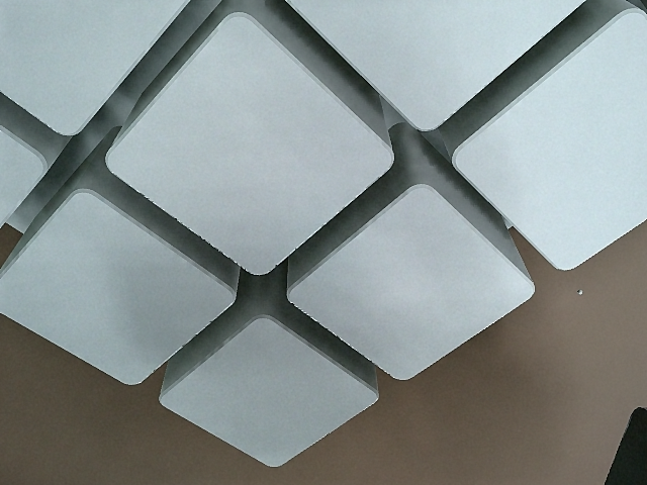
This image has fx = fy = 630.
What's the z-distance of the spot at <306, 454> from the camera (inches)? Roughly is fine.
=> 6 inches
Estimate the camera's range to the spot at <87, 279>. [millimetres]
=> 92 millimetres
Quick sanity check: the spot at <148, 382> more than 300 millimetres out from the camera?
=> No
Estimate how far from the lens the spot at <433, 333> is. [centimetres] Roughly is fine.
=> 10 centimetres
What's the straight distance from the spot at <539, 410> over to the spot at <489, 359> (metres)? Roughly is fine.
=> 0.02 metres
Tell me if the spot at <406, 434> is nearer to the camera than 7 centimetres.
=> No
